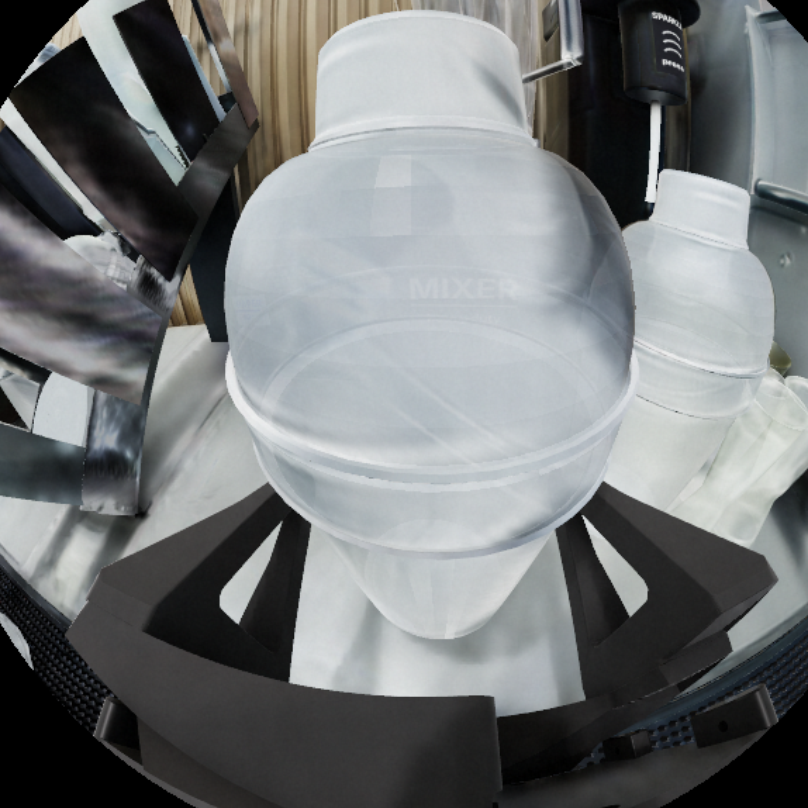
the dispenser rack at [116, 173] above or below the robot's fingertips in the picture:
above
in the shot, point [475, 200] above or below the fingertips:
above
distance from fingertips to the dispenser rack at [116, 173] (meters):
0.272
